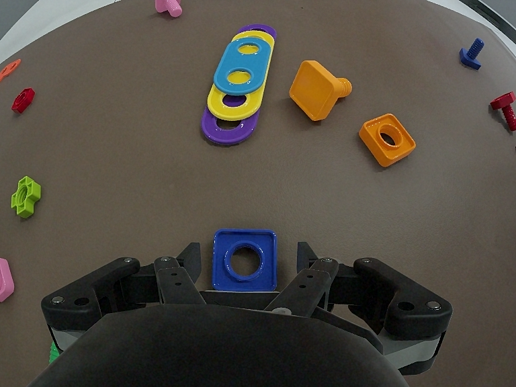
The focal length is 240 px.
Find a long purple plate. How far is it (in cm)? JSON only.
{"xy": [223, 135], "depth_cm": 20.8}
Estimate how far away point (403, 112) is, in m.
0.227
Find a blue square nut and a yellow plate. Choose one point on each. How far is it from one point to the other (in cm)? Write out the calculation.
Blue square nut: pixel (266, 283), depth ≈ 15.7 cm
Yellow plate: pixel (216, 105), depth ≈ 21.6 cm
Difference in the image plane ≈ 15.1 cm
Depth difference = 21.6 − 15.7 = 5.9 cm
Straight-line distance = √(difference in the image plane² + depth difference²) = √(15.1² + 5.9²) = 16.2 cm
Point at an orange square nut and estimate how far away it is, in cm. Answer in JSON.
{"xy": [383, 123], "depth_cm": 20.8}
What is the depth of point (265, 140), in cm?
21.1
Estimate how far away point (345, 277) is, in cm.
10.3
